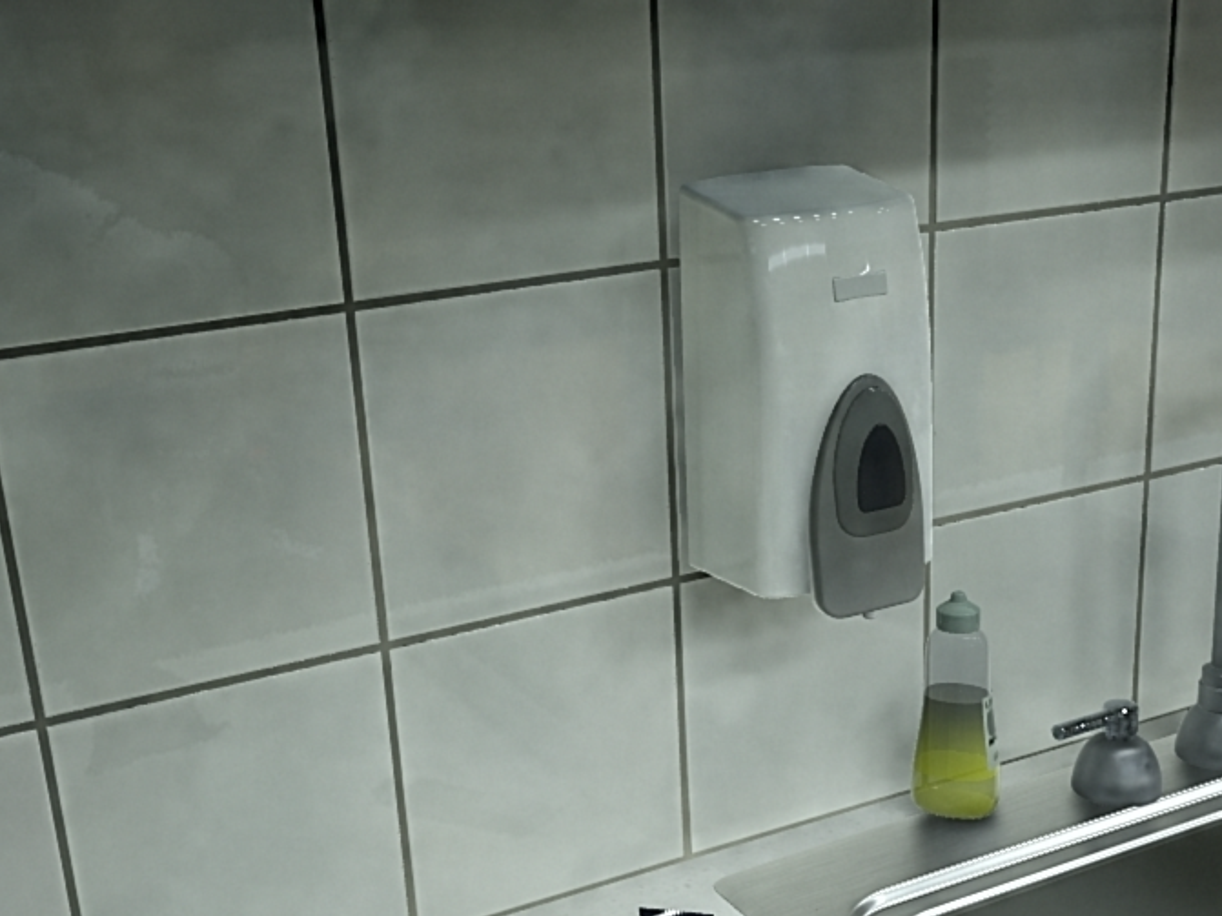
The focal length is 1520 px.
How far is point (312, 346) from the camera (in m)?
0.84
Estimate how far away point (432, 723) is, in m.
0.94
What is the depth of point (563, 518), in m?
0.94
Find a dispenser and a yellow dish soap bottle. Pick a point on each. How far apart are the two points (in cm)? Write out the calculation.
Dispenser: pixel (889, 563), depth: about 90.9 cm
Yellow dish soap bottle: pixel (964, 740), depth: about 104.2 cm
Offset across the image: about 14.8 cm
Depth offset = 104.2 - 90.9 = 13.3 cm
Distance = sqrt(offset across the image^2 + depth offset^2) = sqrt(14.8^2 + 13.3^2) = 19.9 cm
